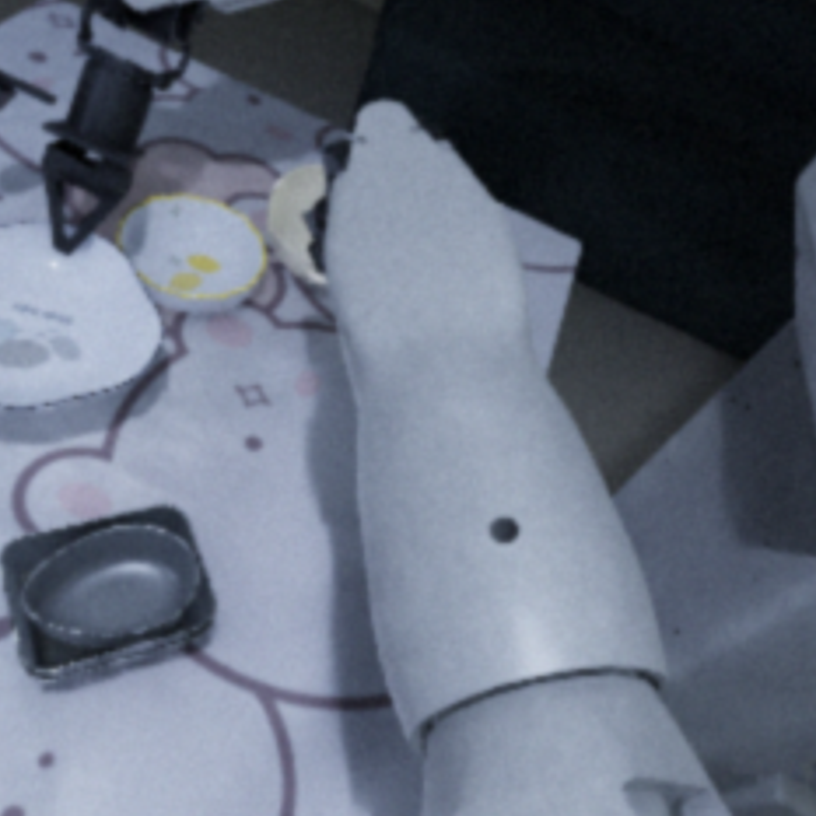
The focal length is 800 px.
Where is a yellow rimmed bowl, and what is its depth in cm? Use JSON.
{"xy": [201, 250], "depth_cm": 84.6}
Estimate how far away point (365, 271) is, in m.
0.369
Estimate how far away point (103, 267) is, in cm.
70.2
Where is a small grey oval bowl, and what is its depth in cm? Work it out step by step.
Pixel: (106, 583)
Endpoints: (24, 586), (196, 586)
Span in pixels = 196 - 24 = 172 px
Physical span ~ 11.7 cm
Depth = focal length * physical span / span in pixels = 800 * 11.7 / 172 = 54.4 cm
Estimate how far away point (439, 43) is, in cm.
188.1
